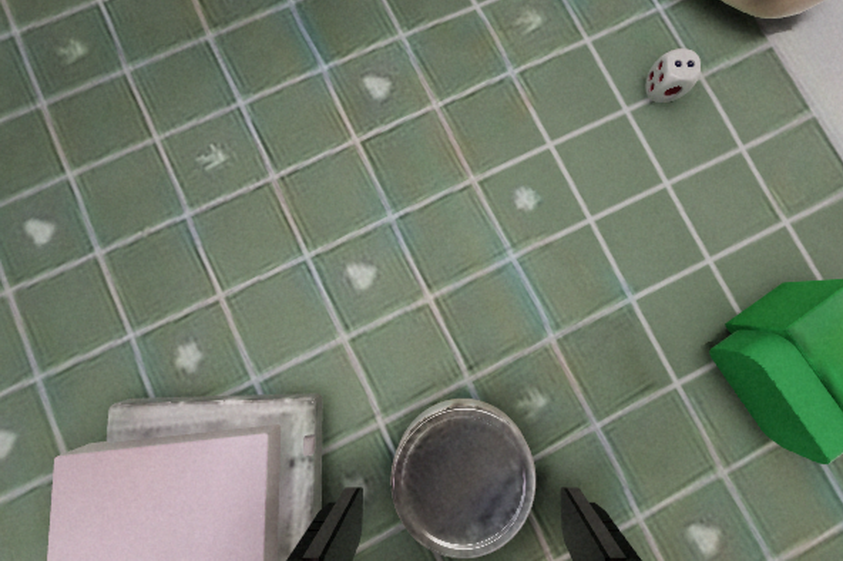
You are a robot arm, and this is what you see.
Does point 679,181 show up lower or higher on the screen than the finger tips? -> higher
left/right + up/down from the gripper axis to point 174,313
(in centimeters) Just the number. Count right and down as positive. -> [-15.0, -8.3]
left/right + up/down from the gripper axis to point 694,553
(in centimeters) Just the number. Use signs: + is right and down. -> [11.5, 3.5]
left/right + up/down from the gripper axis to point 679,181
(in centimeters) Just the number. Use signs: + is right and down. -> [12.2, -15.6]
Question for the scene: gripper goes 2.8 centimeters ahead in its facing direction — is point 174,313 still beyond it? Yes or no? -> no
